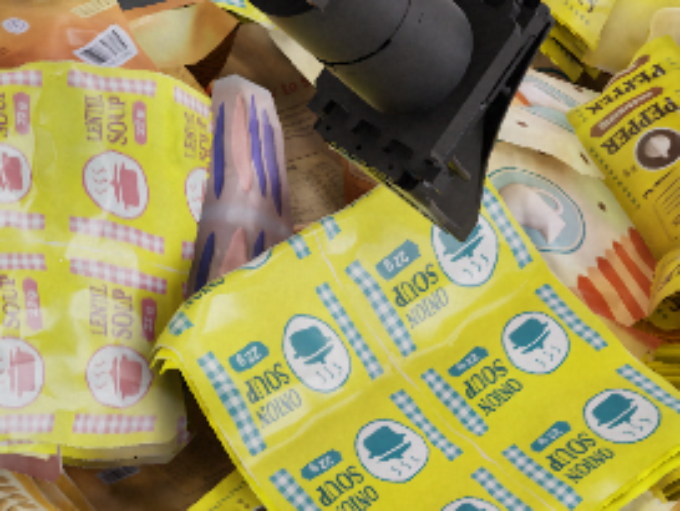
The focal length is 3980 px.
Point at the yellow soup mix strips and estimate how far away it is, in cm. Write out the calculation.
Position in the image: (83, 317)
Edges: (68, 60), (68, 463)
Apparent span = 463 − 60 = 403 px
Actual span ≈ 18.8 cm
Depth = focal length × actual span / apparent span = 3980 × 18.8 / 403 = 185.7 cm
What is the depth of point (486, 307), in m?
1.880
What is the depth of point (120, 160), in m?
1.874
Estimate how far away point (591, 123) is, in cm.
201.3
